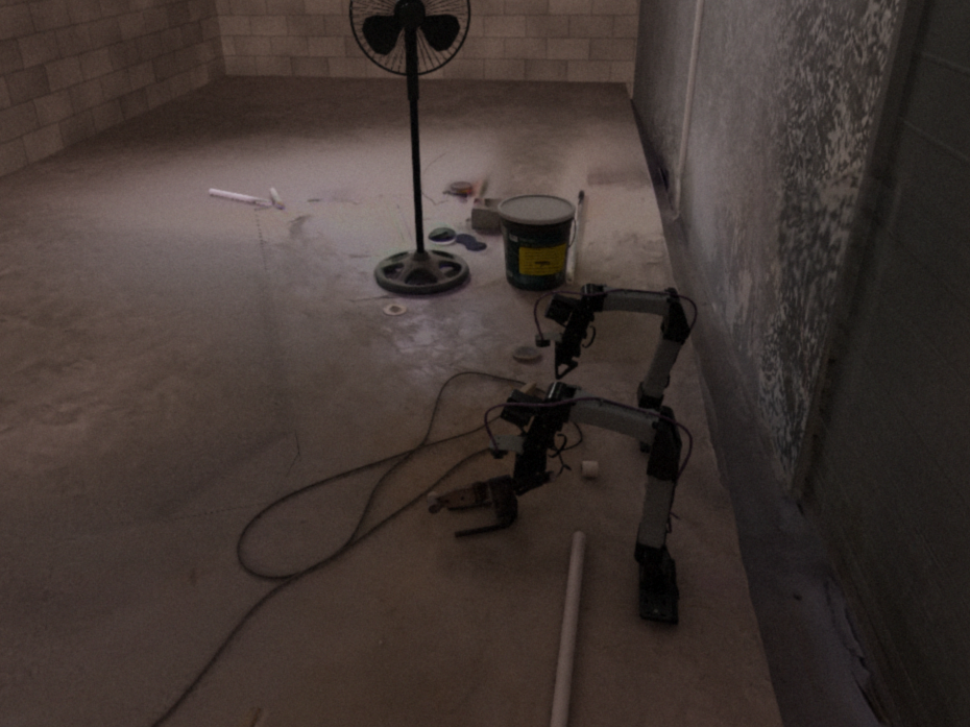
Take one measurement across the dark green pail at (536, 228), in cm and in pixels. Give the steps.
Physical span: about 44.1 cm
Edges: (536, 194), (536, 291)
Apparent span = 291 - 194 = 97 px
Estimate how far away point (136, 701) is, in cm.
156.5
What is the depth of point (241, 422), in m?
2.426
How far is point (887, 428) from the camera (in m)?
1.729
